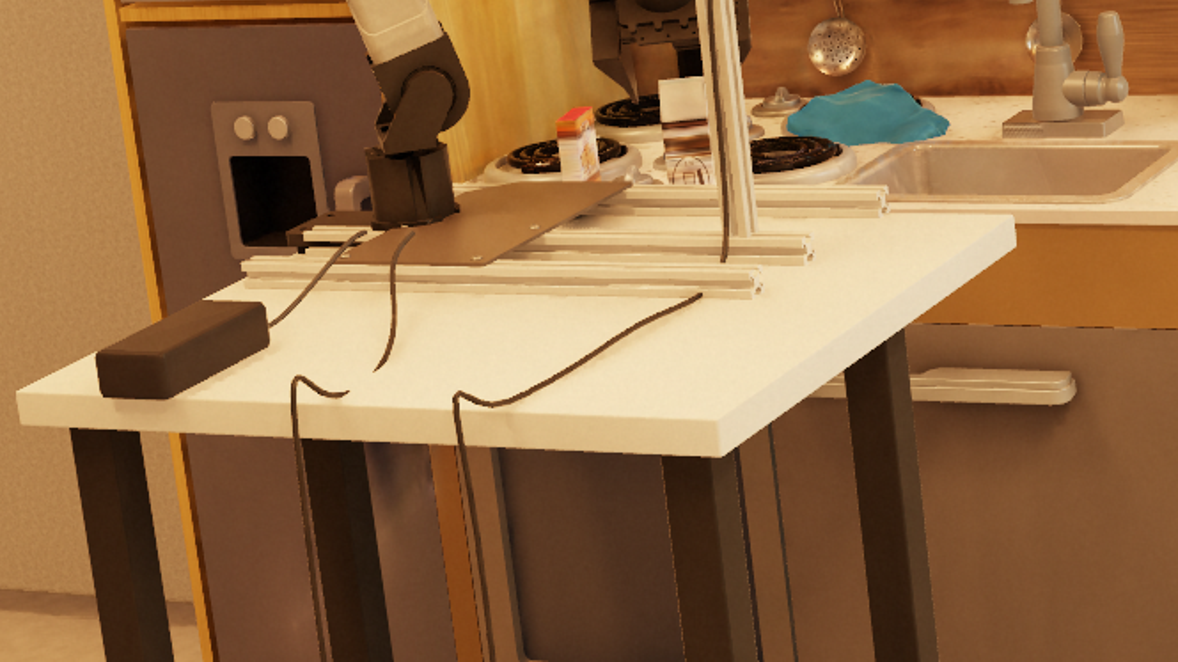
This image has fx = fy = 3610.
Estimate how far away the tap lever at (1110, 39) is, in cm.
301.7
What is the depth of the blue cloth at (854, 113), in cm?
307.6
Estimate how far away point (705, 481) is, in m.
2.241
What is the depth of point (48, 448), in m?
3.913
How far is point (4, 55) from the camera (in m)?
3.809
